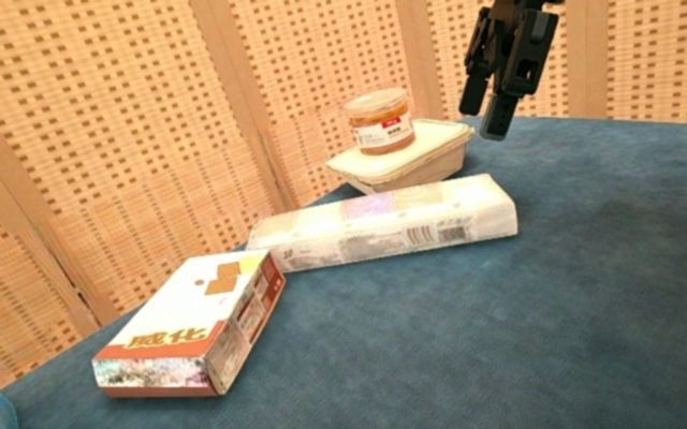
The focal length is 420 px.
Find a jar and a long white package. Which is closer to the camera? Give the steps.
Jar: pixel (369, 132), depth ≈ 59.3 cm
Long white package: pixel (419, 228), depth ≈ 44.4 cm
Compare the depths: 44.4 < 59.3
Closer: long white package
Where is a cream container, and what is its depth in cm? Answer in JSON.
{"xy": [441, 167], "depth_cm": 59.5}
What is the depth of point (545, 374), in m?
0.286
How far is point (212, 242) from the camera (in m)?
0.865
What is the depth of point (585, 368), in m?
0.283
